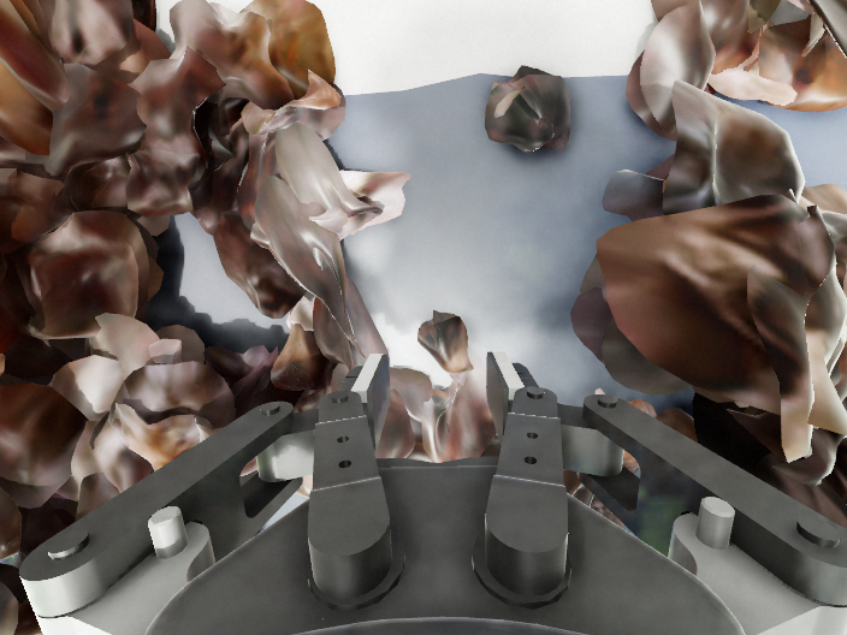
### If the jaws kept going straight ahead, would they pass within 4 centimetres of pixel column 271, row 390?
nope

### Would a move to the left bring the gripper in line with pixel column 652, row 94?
nope

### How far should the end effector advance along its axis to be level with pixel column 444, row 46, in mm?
74 millimetres

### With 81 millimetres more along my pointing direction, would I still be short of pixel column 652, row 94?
nope

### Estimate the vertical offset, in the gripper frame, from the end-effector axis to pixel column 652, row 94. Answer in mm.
up by 118 millimetres

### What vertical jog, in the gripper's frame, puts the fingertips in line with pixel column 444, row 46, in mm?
up by 143 millimetres

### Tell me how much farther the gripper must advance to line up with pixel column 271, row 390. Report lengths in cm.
4.5 centimetres

